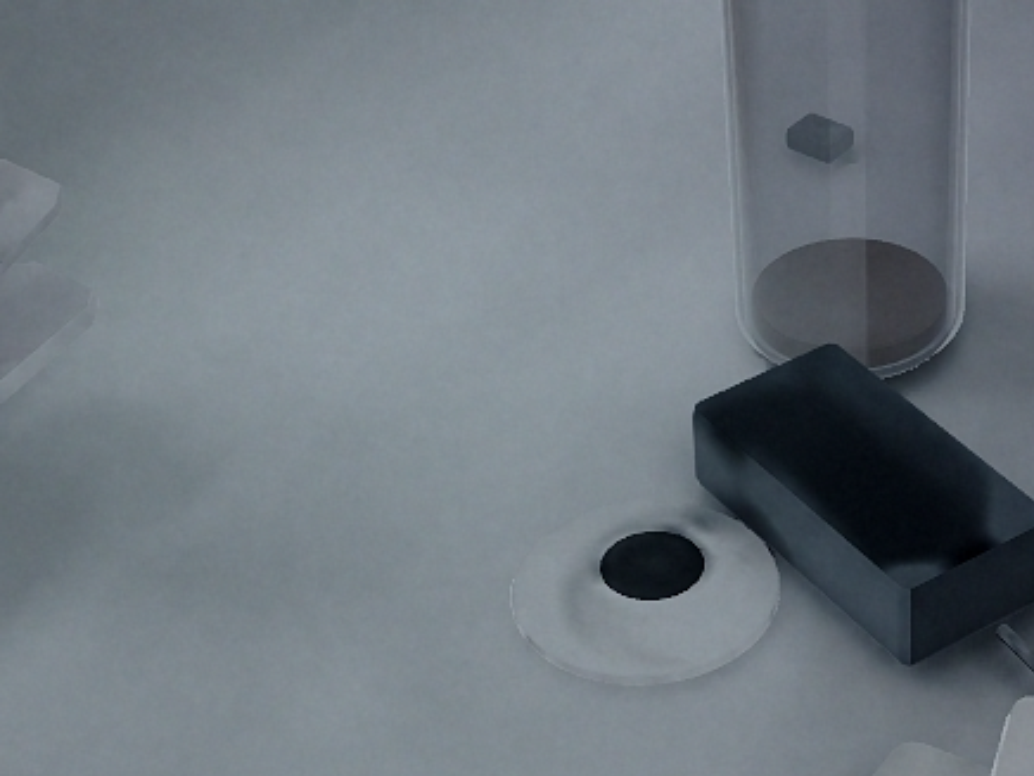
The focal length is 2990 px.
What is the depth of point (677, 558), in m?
0.832
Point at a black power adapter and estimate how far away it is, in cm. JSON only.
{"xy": [843, 442], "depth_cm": 82.5}
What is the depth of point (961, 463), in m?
0.815
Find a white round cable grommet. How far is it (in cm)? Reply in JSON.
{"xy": [686, 613], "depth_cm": 81.4}
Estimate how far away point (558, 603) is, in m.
0.821
